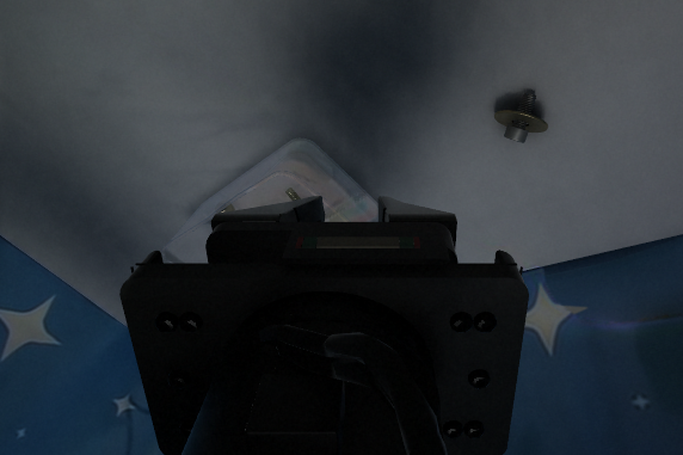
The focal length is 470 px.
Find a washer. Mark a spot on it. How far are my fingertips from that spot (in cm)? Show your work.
Where the fingertips would meet: at (351, 209), depth ≈ 21.9 cm
Washer: at (534, 121), depth ≈ 27.3 cm
Ahead = object depth - fingertip depth = 27.3 - 21.9 = 5.4 cm
Right of the fingertips ≈ 10.3 cm
Down from the fingertips ≈ -4.7 cm
Straight-line distance = √(ahead² + right² + down²) = √(5.4² + 10.3² + (-4.7)²) = 12.5 cm
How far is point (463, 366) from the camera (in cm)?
12.6
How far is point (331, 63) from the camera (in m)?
0.286
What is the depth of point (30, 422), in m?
0.417
